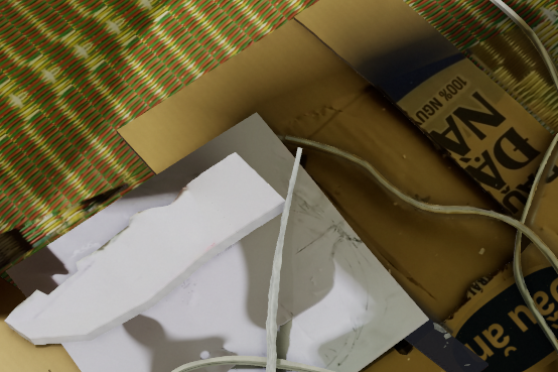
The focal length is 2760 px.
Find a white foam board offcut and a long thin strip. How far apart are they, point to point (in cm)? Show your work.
White foam board offcut: at (80, 302), depth ~ 234.9 cm
Long thin strip: at (517, 253), depth ~ 236.9 cm
Gap in the image plane ~ 37.7 cm
Depth gap = 236.9 - 234.9 = 2.0 cm
Straight-line distance = sqrt(gap in the image plane**2 + depth gap**2) = sqrt(37.7**2 + 2.0**2) = 37.8 cm
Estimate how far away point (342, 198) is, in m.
2.405
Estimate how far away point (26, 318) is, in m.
2.341
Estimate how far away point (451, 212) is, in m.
2.382
